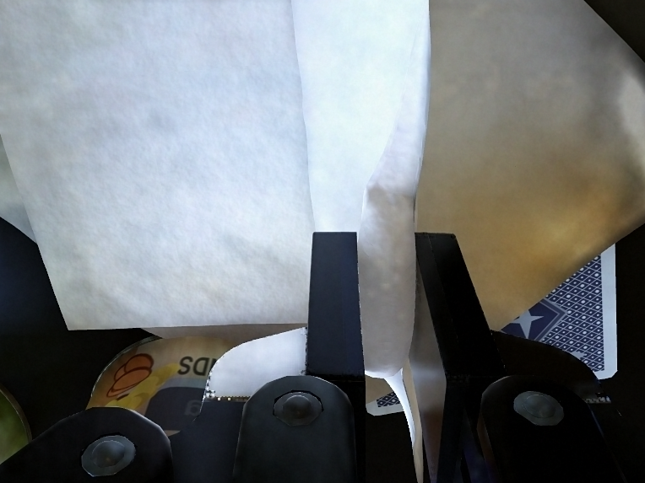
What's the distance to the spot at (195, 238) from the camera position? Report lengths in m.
0.194
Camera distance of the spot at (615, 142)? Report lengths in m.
0.180
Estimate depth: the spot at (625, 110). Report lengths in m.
0.176
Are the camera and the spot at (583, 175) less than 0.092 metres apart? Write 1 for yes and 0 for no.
0
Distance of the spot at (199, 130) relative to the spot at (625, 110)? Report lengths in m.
0.117
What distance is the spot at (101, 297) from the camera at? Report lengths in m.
0.203
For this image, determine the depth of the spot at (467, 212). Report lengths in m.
0.192
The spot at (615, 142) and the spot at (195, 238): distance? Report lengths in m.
0.124
